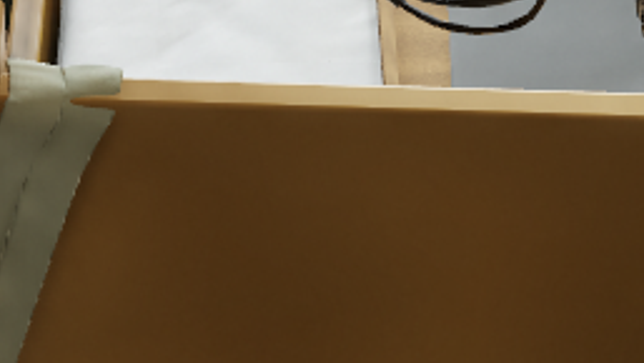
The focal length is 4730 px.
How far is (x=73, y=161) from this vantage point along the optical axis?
92.90 inches

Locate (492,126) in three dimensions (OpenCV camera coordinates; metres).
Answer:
(0.084, -0.027, 2.341)

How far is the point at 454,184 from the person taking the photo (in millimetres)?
2374

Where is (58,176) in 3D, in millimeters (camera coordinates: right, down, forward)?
(-131, -3, 2367)

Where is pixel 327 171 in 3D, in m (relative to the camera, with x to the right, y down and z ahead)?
(0.003, -0.005, 2.371)

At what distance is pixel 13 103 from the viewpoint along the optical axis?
2338 mm

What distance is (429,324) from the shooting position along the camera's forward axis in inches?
96.72

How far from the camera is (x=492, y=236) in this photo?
2403 millimetres

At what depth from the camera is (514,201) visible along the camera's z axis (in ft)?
7.818

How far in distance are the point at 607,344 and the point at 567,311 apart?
0.034 m

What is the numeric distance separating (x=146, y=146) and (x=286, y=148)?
7.0cm

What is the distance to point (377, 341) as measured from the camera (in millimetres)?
2469

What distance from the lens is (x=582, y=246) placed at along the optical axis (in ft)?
7.897

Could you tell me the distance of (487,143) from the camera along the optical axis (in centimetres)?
235.1

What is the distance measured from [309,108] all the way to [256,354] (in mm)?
192
